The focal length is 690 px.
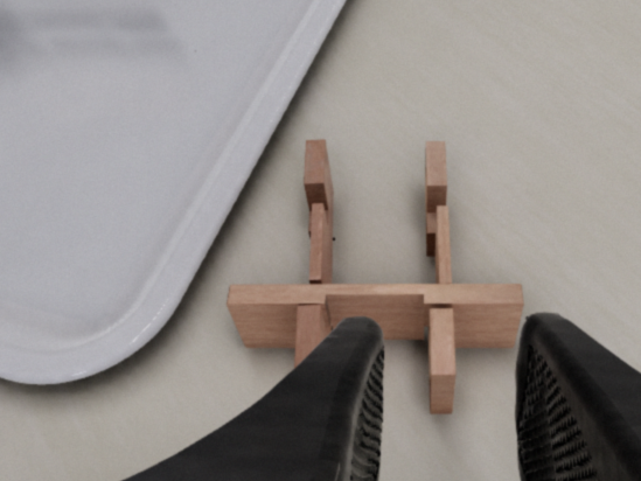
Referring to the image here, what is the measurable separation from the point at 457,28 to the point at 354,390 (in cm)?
21.9

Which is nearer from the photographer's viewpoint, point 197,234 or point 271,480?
point 271,480

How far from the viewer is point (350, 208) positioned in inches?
8.74

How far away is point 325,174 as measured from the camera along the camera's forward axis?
0.658 feet

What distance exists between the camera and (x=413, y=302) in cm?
17.5

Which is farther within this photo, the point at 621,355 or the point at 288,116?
the point at 288,116

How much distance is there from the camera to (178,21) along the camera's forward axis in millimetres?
281

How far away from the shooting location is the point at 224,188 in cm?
21.5

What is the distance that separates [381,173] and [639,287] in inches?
3.50

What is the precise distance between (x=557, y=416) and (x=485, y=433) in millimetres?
90

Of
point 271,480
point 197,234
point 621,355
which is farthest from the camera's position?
point 197,234

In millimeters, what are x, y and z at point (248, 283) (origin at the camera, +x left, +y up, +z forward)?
(21, -12, 210)

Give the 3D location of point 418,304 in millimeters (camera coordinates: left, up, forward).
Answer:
(-25, -16, 175)

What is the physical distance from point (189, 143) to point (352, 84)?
6.3 centimetres

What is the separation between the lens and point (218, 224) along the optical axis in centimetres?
20.9

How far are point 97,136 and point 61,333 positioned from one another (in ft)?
0.249

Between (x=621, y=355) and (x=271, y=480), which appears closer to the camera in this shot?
(x=271, y=480)

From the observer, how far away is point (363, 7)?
28.2 cm

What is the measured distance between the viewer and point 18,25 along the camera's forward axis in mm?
289

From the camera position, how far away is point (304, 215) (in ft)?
0.730

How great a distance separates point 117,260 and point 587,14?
0.200 metres

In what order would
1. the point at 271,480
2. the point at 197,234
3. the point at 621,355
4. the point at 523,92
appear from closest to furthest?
1. the point at 271,480
2. the point at 621,355
3. the point at 197,234
4. the point at 523,92

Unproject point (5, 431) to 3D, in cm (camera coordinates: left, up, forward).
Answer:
(8.1, -4.9, 19.3)
